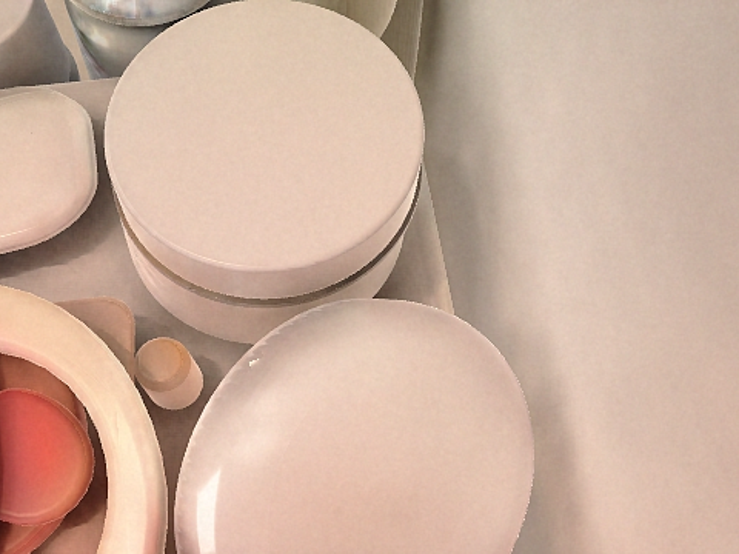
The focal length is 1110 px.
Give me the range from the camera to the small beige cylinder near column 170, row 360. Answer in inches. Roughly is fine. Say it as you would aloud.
Nine inches.

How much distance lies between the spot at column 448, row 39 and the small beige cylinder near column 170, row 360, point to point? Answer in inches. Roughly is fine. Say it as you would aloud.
Four inches.

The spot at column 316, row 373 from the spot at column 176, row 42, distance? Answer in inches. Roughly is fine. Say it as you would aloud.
Three inches.

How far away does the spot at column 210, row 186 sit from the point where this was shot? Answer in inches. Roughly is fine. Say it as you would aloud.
Eight inches.

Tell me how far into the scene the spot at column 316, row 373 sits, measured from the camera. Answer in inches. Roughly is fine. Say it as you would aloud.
Eight inches.

